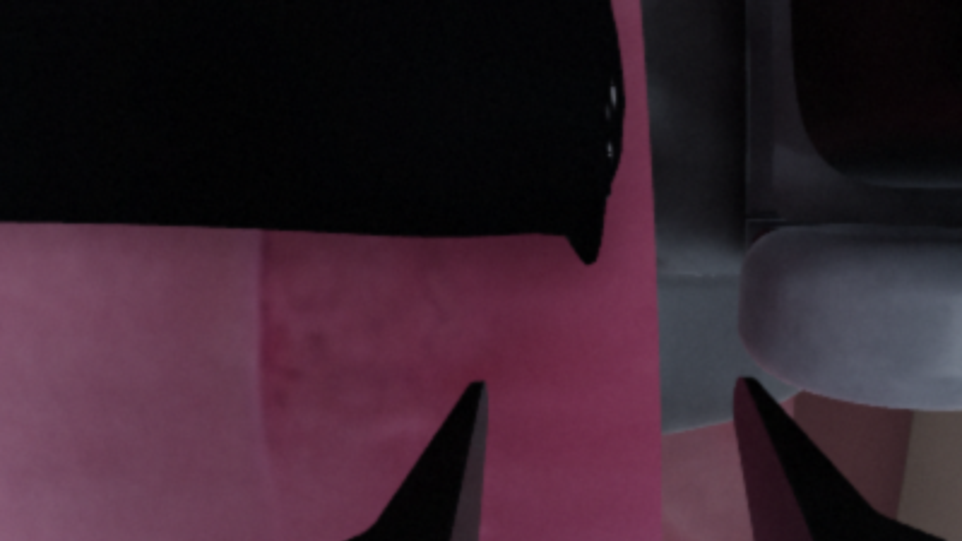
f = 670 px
How far forward is pixel (895, 241), measured from the fingertips along where the gripper points? A rough figure will do.
Answer:
11 centimeters
Checking alignment with pixel (895, 241): does the arm go left or right?
Answer:
Right
Check whether pixel (590, 56) sits less than 16 centimeters away from the jaw tips. (Y/N)
Answer:
Y
